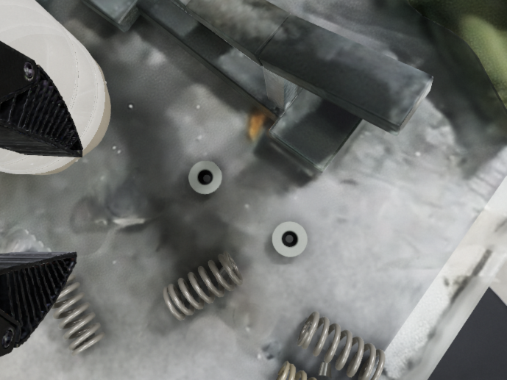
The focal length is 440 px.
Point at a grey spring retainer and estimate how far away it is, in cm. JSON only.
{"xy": [277, 239], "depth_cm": 31.6}
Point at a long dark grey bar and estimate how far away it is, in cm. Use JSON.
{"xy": [309, 57], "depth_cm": 21.1}
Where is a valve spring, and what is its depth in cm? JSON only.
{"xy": [185, 311], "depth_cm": 30.3}
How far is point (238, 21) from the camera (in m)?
0.237
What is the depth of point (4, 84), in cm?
13.2
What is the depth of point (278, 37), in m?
0.221
